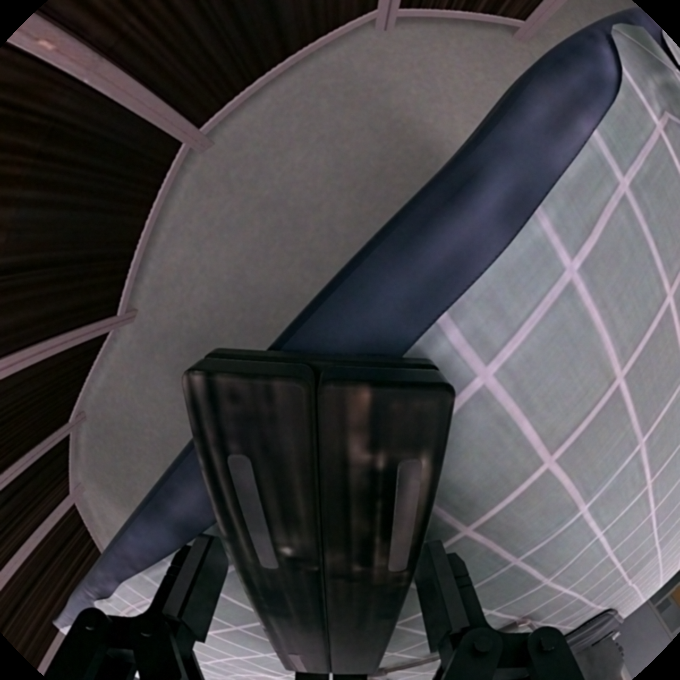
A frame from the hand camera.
depth of the point at (390,190) Answer: 72.6 cm
Need the camera-distance difference: the point at (481,513) minus the point at (422,240). Answer: 2.1 cm
Depth to the point at (560,534), please. Answer: 9.6 cm
Camera-wise, the point at (426,134) or the point at (384,525), which is closer? Answer: the point at (384,525)
